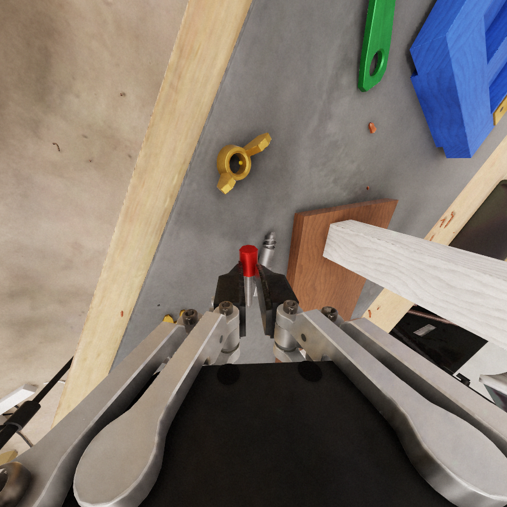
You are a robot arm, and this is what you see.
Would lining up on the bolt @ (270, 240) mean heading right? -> yes
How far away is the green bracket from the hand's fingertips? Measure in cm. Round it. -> 17
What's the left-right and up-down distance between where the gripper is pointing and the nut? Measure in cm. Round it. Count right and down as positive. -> (0, -7)
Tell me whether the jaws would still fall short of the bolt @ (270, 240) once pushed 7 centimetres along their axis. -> no
